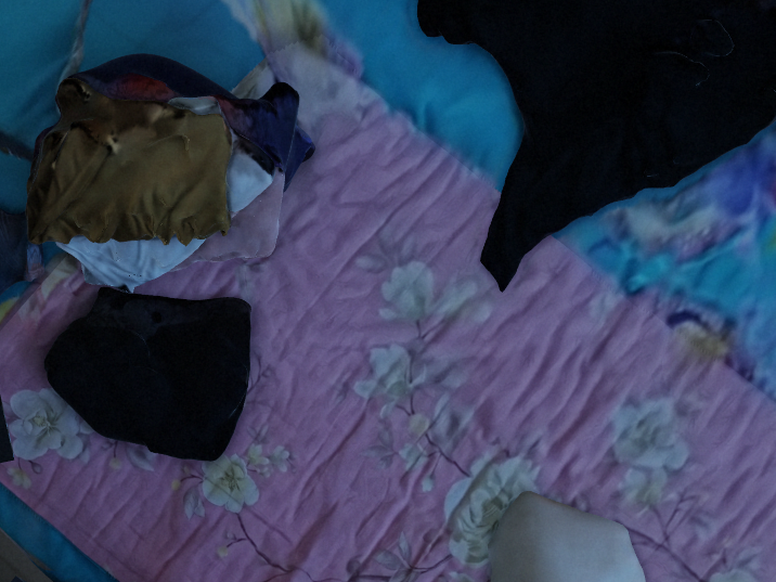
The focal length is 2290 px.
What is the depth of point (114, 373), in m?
3.12
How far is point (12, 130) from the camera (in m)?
3.24
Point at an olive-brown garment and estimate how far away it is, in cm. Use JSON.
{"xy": [127, 163], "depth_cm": 301.4}
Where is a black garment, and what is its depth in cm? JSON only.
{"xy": [189, 379], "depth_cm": 312.7}
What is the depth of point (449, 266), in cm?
321.2
